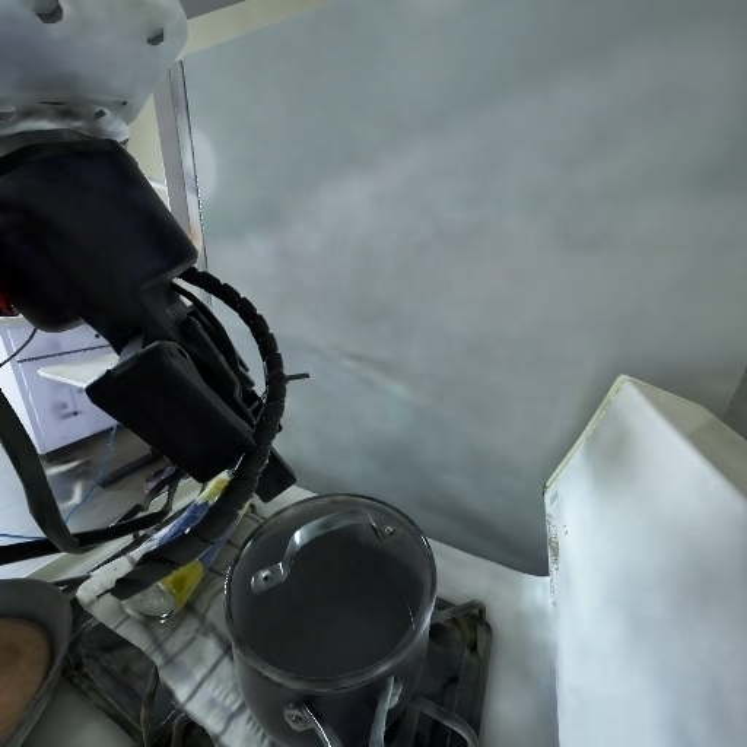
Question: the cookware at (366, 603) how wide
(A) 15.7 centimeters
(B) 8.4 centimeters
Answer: A

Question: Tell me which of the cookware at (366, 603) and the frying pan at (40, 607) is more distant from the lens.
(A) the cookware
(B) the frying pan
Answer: B

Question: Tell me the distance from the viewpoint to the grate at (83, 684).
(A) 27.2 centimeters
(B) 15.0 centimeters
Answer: A

